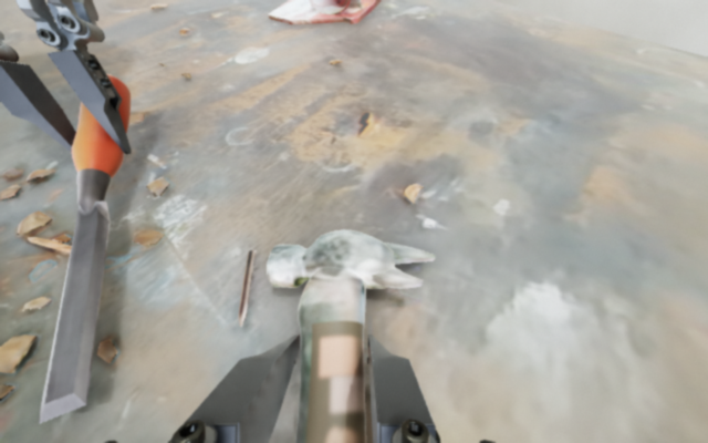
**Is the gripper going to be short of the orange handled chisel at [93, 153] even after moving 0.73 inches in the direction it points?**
Yes

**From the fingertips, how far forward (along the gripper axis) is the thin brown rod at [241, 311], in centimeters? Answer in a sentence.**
Along the gripper's pointing direction, the thin brown rod at [241, 311] lies ahead of the fingertips by 2 centimeters.

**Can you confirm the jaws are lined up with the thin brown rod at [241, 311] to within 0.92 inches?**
No

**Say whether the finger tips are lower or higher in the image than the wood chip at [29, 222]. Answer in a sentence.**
In the image, the finger tips appear lower than the wood chip at [29, 222].

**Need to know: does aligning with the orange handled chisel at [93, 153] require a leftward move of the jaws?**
Yes

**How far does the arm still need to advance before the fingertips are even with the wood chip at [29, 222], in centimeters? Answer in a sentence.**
Only counting the approach direction, the wood chip at [29, 222] is forward of the fingertip plane by 5 centimeters.

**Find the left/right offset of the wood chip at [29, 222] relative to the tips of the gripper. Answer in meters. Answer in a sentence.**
The off-center distance of the wood chip at [29, 222] from the gripper centerline is 0.21 meters to the left.

